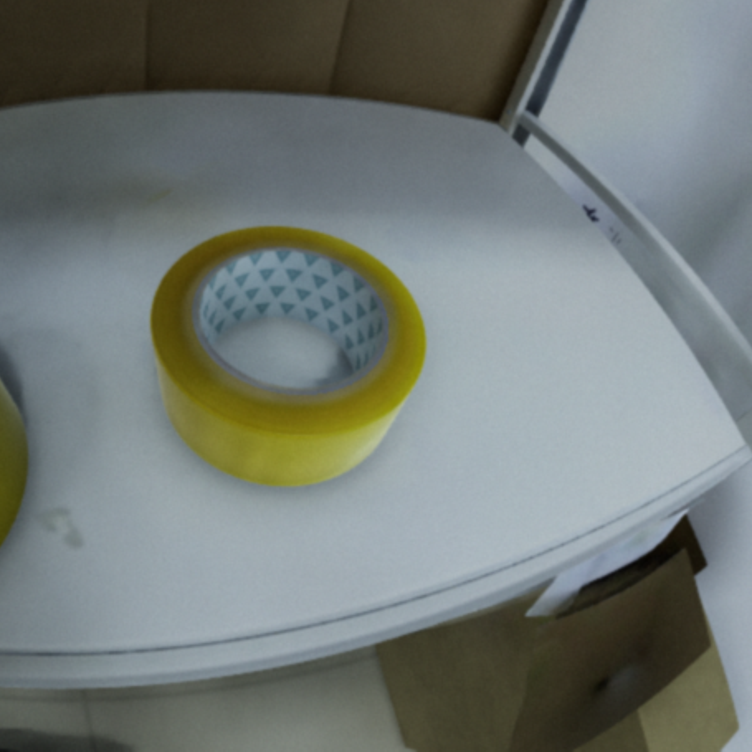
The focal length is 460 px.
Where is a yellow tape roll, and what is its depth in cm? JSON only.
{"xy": [230, 412], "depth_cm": 15.6}
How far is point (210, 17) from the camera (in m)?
0.391
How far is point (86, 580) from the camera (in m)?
0.149
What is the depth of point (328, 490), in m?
0.195
